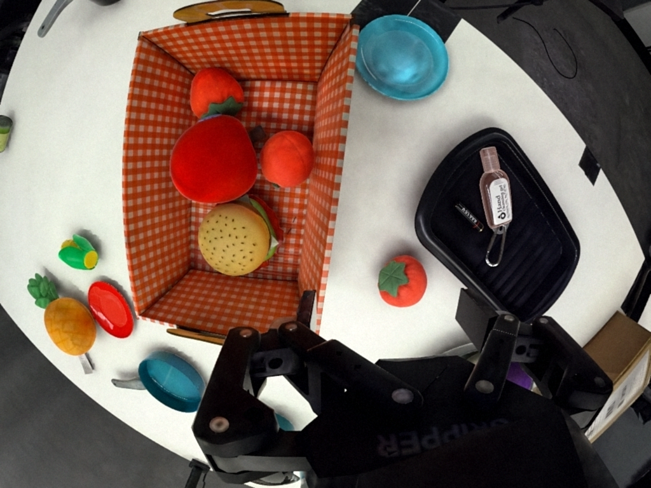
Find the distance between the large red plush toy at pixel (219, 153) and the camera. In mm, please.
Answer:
about 196mm
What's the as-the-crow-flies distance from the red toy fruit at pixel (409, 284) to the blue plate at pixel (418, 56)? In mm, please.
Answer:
about 236mm
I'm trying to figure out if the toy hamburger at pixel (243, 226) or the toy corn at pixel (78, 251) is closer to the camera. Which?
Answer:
the toy hamburger
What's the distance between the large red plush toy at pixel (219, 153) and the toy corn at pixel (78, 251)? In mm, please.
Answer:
about 273mm
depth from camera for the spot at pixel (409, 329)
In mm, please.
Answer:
about 328mm
